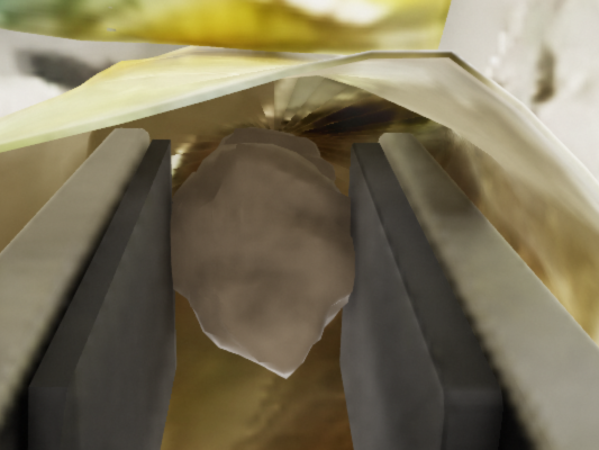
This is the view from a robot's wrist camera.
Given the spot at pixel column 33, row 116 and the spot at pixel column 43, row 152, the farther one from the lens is the spot at pixel column 43, row 152.
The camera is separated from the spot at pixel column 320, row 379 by 12.9 centimeters.
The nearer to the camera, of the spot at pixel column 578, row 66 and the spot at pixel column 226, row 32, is the spot at pixel column 226, row 32.
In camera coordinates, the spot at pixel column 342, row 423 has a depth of 11.9 centimeters.
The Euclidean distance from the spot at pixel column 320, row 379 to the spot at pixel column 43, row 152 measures 5.5 centimeters.
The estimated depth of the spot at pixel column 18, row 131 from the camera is 6.3 centimeters.
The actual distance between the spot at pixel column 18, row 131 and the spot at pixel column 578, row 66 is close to 13.2 centimeters.
